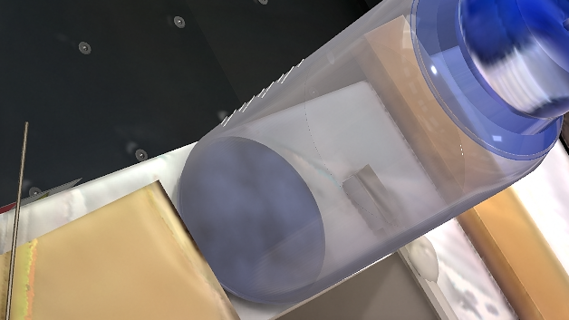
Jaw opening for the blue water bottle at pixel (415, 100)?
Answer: 3.9 inches.
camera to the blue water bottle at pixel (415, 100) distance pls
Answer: 24.3 inches.
